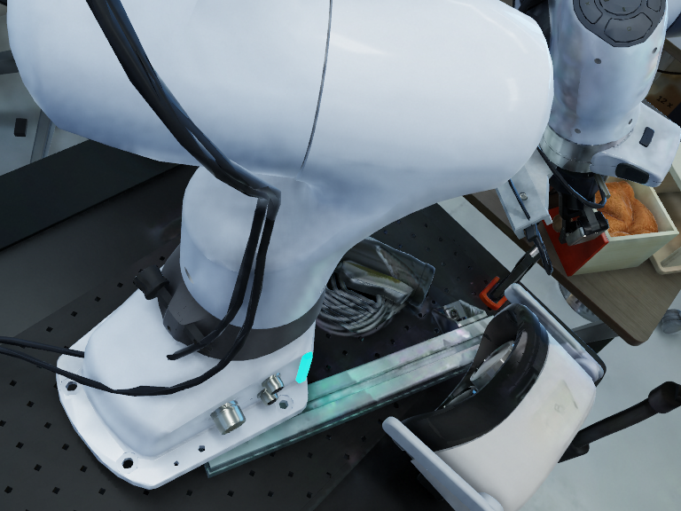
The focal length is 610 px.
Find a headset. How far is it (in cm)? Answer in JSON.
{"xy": [507, 432], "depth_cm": 48.7}
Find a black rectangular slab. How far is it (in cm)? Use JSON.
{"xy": [18, 195], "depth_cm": 63.9}
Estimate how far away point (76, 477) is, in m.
0.52
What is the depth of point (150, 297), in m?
0.44
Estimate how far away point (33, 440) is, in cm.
52.3
